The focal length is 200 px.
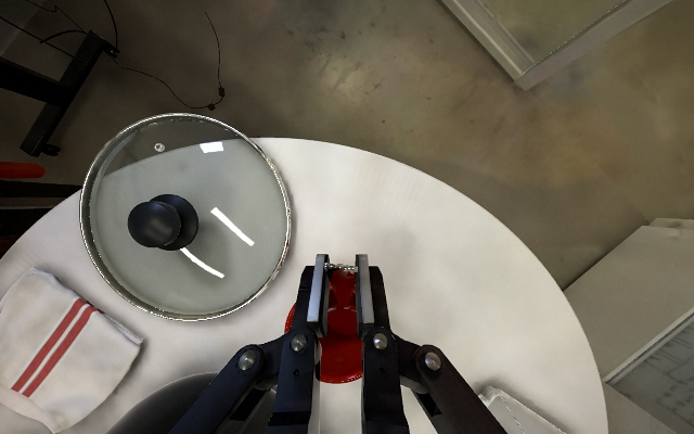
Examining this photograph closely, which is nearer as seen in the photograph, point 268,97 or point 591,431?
point 591,431

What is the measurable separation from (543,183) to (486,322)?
109.4 cm

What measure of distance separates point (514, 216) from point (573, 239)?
0.320 meters

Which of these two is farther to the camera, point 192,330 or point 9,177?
point 9,177

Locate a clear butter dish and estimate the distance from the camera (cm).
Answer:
(485,398), 25.0 cm

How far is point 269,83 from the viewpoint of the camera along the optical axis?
3.056 ft

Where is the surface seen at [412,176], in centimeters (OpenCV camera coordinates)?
(8.0, -5.0, 24.8)

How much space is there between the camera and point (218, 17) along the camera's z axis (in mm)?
907

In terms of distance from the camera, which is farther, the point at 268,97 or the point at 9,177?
the point at 268,97

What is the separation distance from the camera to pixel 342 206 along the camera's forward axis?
0.250 metres

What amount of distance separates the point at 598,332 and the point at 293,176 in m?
1.309

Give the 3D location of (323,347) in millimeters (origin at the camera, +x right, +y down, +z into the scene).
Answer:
(-24, 136, 212)

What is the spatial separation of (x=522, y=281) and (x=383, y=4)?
4.008ft

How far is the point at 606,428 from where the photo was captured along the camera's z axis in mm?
275

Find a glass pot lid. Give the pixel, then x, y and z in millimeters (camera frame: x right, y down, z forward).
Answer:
(200,224), at (-160, 8, 221)

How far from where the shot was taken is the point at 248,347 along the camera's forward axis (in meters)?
0.076

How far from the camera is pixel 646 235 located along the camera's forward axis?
0.944 metres

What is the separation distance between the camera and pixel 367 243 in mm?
254

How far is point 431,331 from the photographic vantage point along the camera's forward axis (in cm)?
26.3

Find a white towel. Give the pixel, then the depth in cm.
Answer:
[43,355], 25.0 cm
